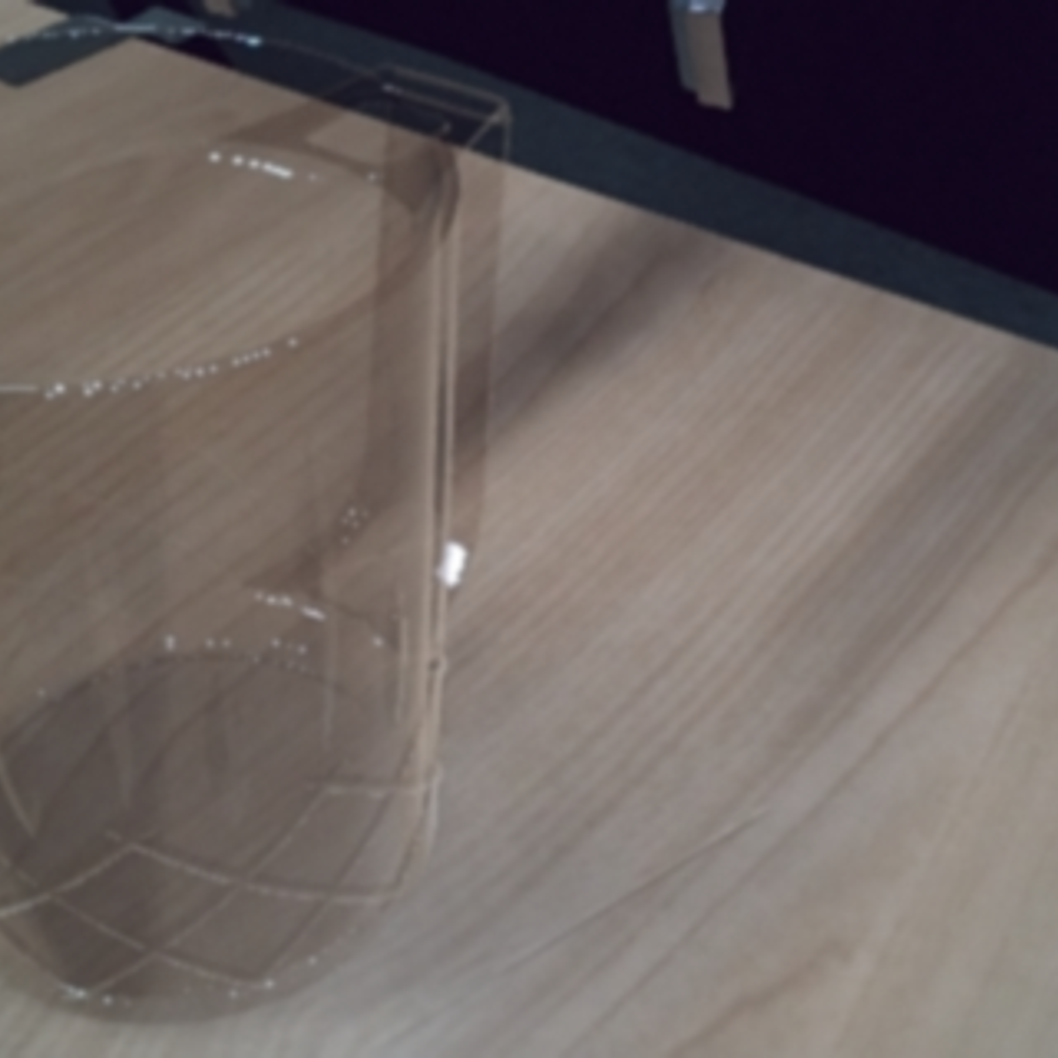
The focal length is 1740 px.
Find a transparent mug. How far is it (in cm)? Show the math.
Pixel: (67, 266)
Edge pixels: (50, 1007), (113, 27)
Size in the image = sqrt((113 - 50)^2 + (1007 - 27)^2) = 982 px
Real size: about 12.0 cm
Distance = focal length * real size / size in the image = 1740 * 12.0 / 982 = 21.3 cm
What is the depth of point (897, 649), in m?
0.273
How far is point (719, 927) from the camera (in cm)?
23.2
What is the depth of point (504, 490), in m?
0.302
